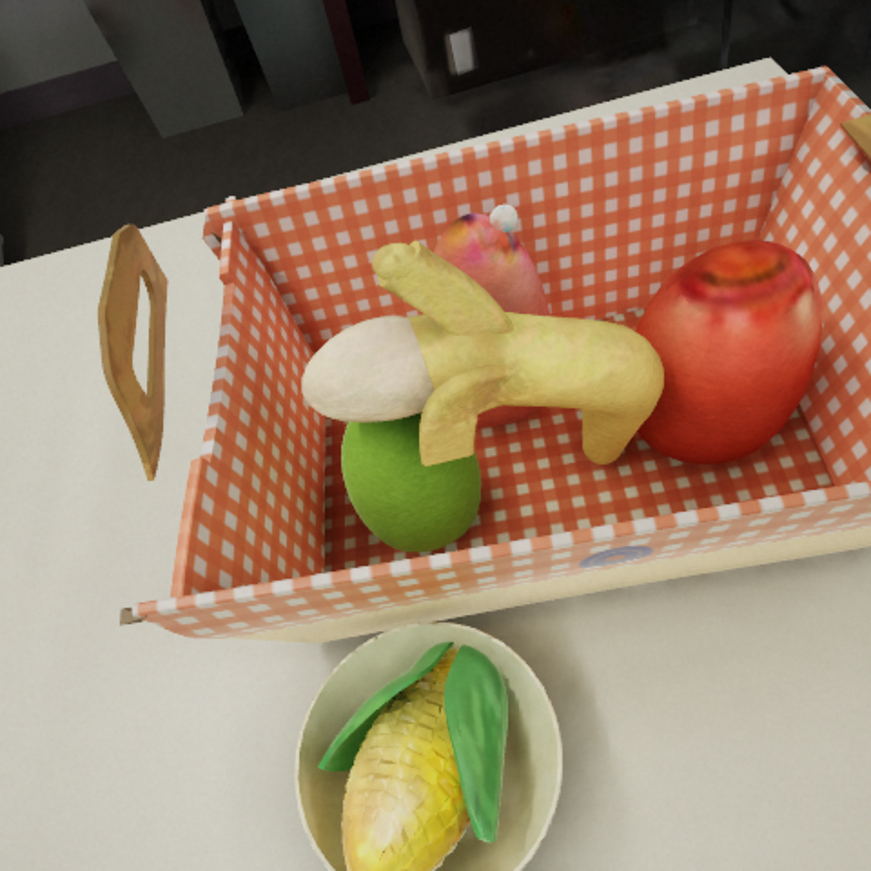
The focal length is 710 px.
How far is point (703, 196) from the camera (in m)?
0.307
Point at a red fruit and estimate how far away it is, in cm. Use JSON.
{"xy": [706, 412], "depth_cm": 25.5}
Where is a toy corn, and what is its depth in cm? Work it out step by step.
Pixel: (425, 775)
Edge pixels: (324, 756), (504, 756)
Apparent size = 504 - 324 = 180 px
Physical size ≈ 5.4 cm
Distance = focal length · physical size / apparent size = 710 · 5.4 / 180 = 21.3 cm
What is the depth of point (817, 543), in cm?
23.4
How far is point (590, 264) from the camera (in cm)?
32.5
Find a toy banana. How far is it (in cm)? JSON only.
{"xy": [574, 363], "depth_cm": 21.4}
